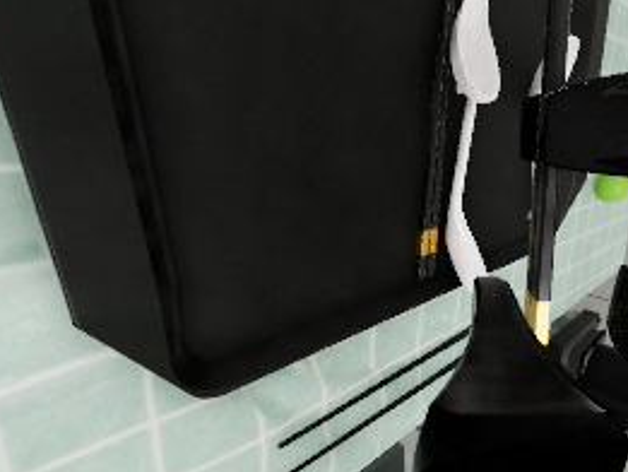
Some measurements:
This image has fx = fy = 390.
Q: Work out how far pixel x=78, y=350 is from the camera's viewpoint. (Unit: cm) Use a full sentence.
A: The z-distance from the camera to pixel x=78, y=350 is 17.8 centimeters.
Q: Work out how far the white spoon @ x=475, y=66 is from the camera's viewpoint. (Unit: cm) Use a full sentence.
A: The z-distance from the camera to the white spoon @ x=475, y=66 is 25.7 centimeters.
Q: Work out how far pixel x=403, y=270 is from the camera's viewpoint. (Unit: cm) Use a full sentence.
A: The z-distance from the camera to pixel x=403, y=270 is 26.9 centimeters.
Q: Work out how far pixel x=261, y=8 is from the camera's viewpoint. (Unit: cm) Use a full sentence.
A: The z-distance from the camera to pixel x=261, y=8 is 19.2 centimeters.
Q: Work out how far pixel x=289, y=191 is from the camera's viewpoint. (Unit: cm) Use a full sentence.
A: The z-distance from the camera to pixel x=289, y=191 is 21.3 centimeters.
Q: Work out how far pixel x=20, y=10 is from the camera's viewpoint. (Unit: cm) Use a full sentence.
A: The z-distance from the camera to pixel x=20, y=10 is 13.1 centimeters.
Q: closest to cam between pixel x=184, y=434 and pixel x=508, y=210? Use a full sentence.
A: Of pixel x=184, y=434 and pixel x=508, y=210, the one in front from the camera's view is pixel x=184, y=434.
